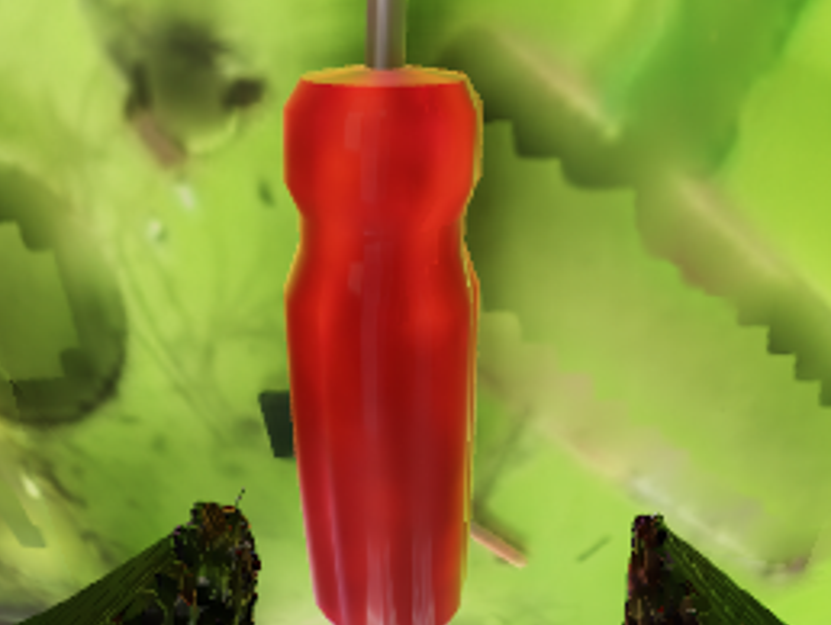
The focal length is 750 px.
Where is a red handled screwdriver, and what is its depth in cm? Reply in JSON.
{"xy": [410, 465], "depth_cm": 11.8}
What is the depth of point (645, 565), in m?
0.09
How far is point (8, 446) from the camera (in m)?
0.15
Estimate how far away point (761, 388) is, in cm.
14.9
